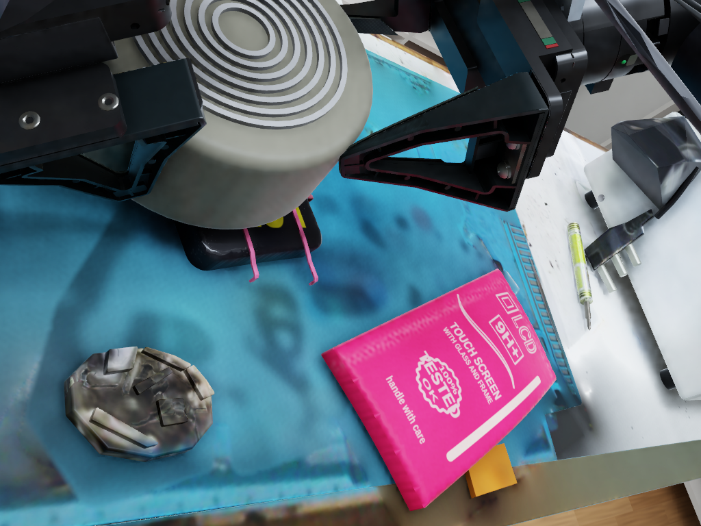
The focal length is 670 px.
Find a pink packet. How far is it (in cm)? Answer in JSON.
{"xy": [452, 393], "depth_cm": 34.9}
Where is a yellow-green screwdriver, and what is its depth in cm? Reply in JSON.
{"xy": [587, 298], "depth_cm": 54.0}
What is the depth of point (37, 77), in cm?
17.8
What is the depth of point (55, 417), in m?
0.228
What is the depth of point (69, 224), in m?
0.265
